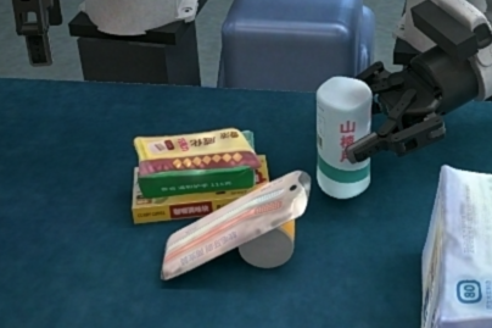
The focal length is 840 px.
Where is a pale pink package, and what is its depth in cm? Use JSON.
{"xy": [241, 226], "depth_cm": 82.2}
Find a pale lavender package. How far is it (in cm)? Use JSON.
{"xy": [475, 239], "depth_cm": 73.7}
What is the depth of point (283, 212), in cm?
81.0
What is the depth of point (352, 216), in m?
0.93
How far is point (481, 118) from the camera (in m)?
1.10
